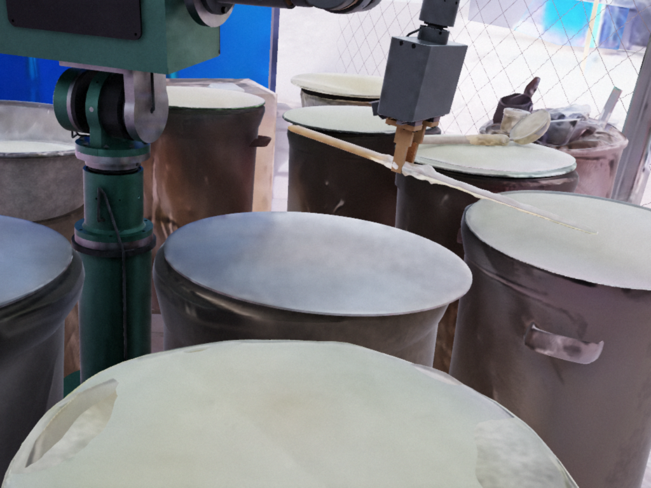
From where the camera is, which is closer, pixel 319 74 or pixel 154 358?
pixel 154 358

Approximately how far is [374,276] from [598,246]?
38.8 cm

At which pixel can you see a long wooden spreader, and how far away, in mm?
(409, 169), 954 mm

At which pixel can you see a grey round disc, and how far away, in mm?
(382, 271), 956 mm

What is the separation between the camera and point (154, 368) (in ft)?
2.270

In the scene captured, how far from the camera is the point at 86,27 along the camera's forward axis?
1.172 metres

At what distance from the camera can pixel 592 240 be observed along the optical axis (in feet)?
3.776

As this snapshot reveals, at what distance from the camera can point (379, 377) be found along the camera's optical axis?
0.707m

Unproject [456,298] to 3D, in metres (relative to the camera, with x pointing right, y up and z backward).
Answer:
(0.154, -0.064, -0.921)

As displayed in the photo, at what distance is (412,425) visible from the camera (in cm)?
63.9

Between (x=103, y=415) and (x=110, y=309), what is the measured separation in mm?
778

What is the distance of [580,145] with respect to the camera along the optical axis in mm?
1942

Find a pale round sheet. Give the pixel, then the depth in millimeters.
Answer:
[63, 420], 596 millimeters

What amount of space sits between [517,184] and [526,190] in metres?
0.097

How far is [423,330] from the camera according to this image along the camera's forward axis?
3.065ft

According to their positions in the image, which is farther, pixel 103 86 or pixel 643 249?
pixel 103 86

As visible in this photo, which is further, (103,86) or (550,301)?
(103,86)

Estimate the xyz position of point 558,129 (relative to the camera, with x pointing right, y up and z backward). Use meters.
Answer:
(0.600, 0.295, -2.014)

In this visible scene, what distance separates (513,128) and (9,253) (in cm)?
119.5

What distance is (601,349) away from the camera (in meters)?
1.123
